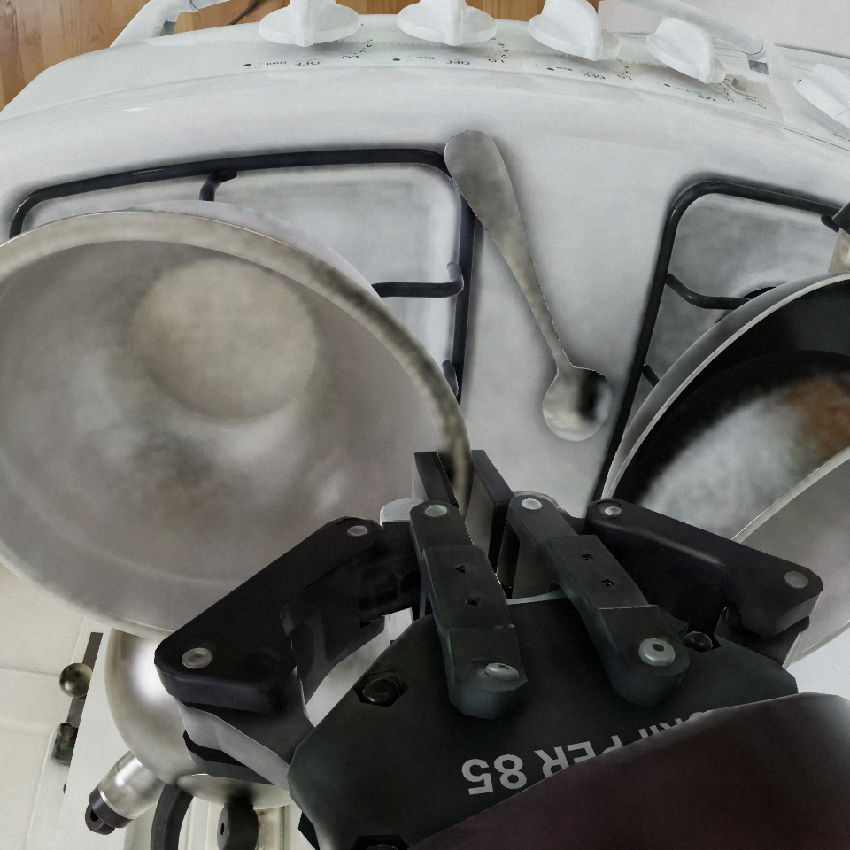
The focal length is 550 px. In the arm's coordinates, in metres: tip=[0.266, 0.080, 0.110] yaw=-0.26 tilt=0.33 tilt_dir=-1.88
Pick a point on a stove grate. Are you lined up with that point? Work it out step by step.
Stove grate: at (127, 178)
Where the gripper would land: (401, 290)
Offset right in the image: about -0.127 m
Offset up in the image: about 0.074 m
Image right, in the arm's axes = (cos(yaw), sin(yaw)) = (cos(-0.26), sin(-0.26)) = (0.966, -0.257)
Image up, in the arm's axes = (-sin(yaw), cos(yaw)) = (0.257, 0.966)
Move = offset right * image right + offset up * image up = -0.127 * (0.966, -0.257) + 0.074 * (0.257, 0.966) = (-0.104, 0.104) m
Goal = tip + move = (0.266, 0.080) + (-0.104, 0.104) = (0.162, 0.184) m
Length of the move = sqrt((-0.104)^2 + 0.104^2) = 0.147 m
Lined up (within 0.02 m)? 0.147 >= 0.02, so no
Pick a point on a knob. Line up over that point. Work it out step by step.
Knob: at (841, 104)
Where the gripper would land: (401, 290)
Offset right in the image: about 0.282 m
Offset up in the image: about 0.149 m
Image right, in the arm's axes = (cos(yaw), sin(yaw)) = (cos(-0.26), sin(-0.26)) = (0.966, -0.257)
Image up, in the arm's axes = (-sin(yaw), cos(yaw)) = (0.257, 0.966)
Move = offset right * image right + offset up * image up = 0.282 * (0.966, -0.257) + 0.149 * (0.257, 0.966) = (0.311, 0.071) m
Goal = tip + move = (0.266, 0.080) + (0.311, 0.071) = (0.577, 0.151) m
Length of the move = sqrt(0.311^2 + 0.071^2) = 0.319 m
Already lined up (within 0.02 m)? 0.319 >= 0.02, so no
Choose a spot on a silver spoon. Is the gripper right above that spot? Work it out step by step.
Silver spoon: at (571, 390)
Where the gripper would land: (401, 290)
Offset right in the image: about 0.087 m
Offset up in the image: about -0.036 m
Image right, in the arm's axes = (cos(yaw), sin(yaw)) = (cos(-0.26), sin(-0.26)) = (0.966, -0.257)
Image up, in the arm's axes = (-sin(yaw), cos(yaw)) = (0.257, 0.966)
Move = offset right * image right + offset up * image up = 0.087 * (0.966, -0.257) + (-0.036) * (0.257, 0.966) = (0.075, -0.057) m
Goal = tip + move = (0.266, 0.080) + (0.075, -0.057) = (0.341, 0.023) m
Length of the move = sqrt(0.075^2 + (-0.057)^2) = 0.094 m
Lined up (within 0.02 m)? 0.094 >= 0.02, so no
